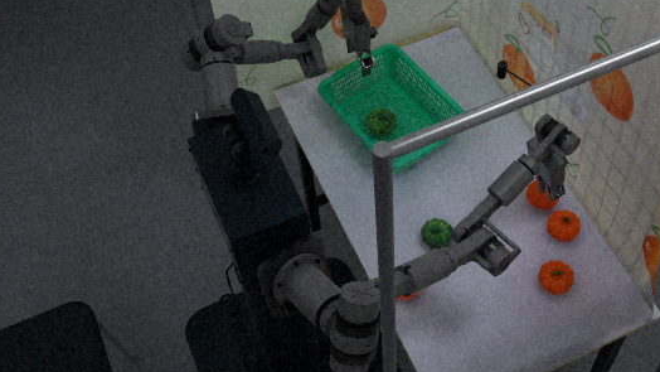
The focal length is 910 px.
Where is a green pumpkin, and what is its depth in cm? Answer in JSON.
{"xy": [383, 125], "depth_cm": 241.9}
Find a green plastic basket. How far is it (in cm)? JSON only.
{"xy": [391, 52], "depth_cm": 251.9}
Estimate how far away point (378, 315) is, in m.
1.67
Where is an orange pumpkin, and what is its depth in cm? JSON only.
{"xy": [557, 223], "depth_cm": 223.2}
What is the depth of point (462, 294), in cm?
218.8
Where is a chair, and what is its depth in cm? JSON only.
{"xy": [59, 360], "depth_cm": 241.4}
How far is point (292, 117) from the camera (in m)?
2.51
